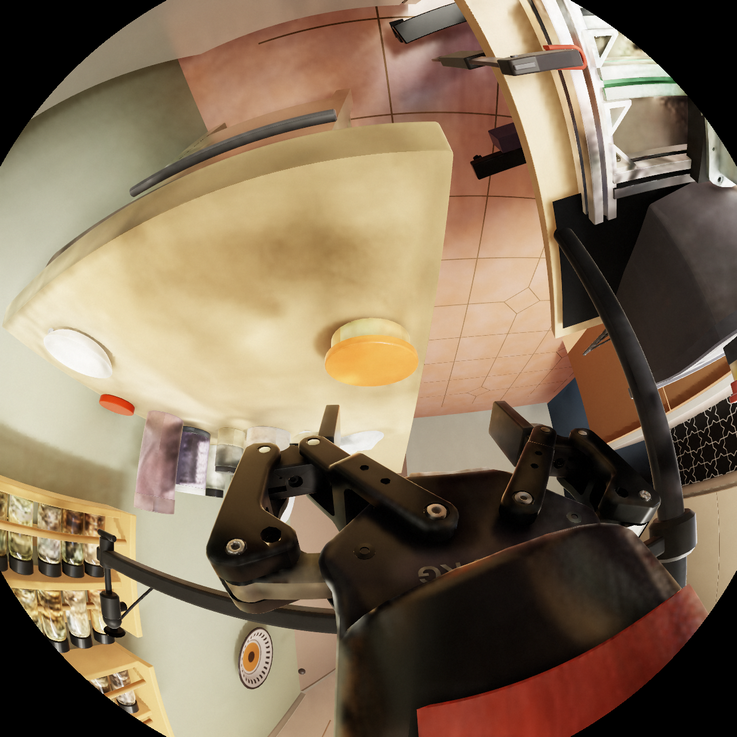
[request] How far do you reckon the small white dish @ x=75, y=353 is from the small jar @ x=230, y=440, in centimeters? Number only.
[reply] 31.7
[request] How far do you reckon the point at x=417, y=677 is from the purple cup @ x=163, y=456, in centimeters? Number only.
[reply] 52.7
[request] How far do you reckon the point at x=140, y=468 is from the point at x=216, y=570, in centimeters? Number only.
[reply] 48.8
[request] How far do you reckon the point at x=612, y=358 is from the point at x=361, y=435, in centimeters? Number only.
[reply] 167.3
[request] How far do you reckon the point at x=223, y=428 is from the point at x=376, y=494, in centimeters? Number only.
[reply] 50.7
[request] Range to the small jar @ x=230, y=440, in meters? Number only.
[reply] 0.483
